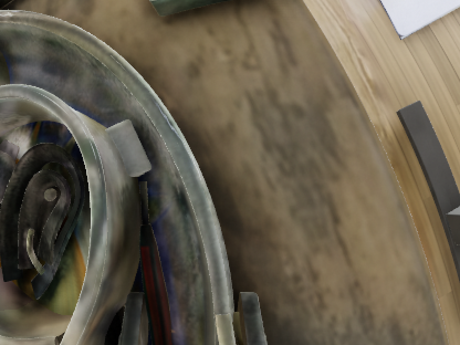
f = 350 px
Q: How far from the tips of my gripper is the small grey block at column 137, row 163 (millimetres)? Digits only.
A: 59
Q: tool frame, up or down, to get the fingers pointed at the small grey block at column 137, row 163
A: up
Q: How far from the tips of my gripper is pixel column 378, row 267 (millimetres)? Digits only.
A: 80
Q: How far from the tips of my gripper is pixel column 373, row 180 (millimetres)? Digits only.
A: 91
